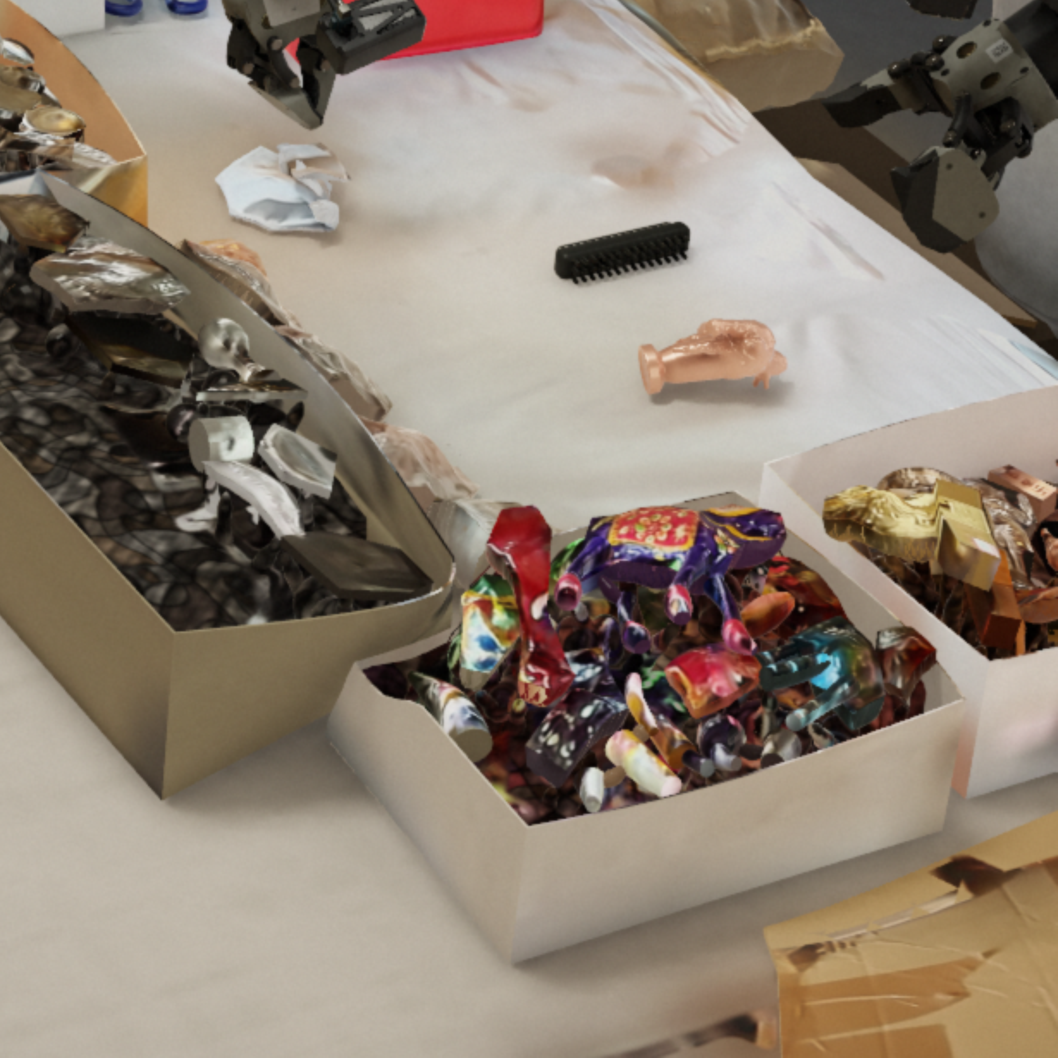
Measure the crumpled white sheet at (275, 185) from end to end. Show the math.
Real size ≈ 7.8 cm
Edges: (218, 184), (331, 187)
Apparent size = √((331 - 218)² + (187 - 184)²) = 113 px
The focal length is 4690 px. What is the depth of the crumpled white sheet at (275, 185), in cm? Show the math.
Depth = focal length · real size / apparent size = 4690 · 7.8 / 113 = 323.7 cm
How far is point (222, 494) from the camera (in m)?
2.746
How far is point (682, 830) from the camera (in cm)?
254.9
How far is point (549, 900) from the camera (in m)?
2.530
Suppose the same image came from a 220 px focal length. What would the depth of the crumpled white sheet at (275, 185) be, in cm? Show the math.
Depth = focal length · real size / apparent size = 220 · 7.8 / 113 = 15.2 cm
